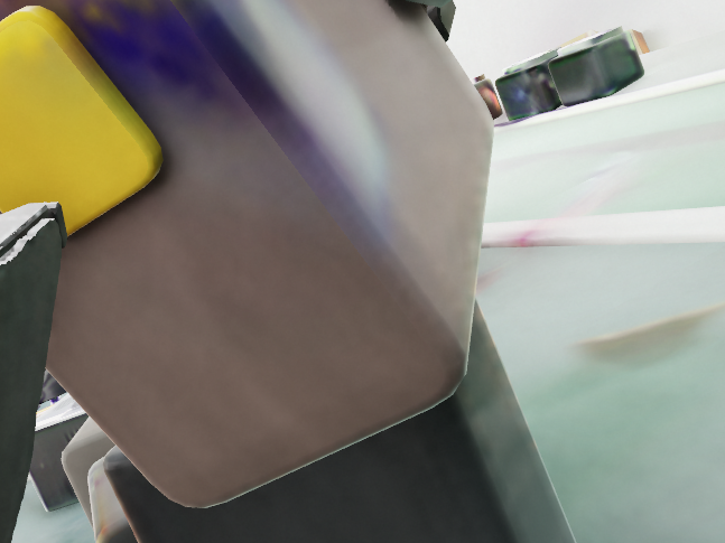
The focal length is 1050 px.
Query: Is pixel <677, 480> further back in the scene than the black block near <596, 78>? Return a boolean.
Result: False
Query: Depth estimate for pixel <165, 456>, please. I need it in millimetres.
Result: 158
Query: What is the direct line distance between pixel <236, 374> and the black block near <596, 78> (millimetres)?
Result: 1372
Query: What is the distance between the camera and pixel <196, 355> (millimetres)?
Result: 148
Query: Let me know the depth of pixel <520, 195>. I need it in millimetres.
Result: 968
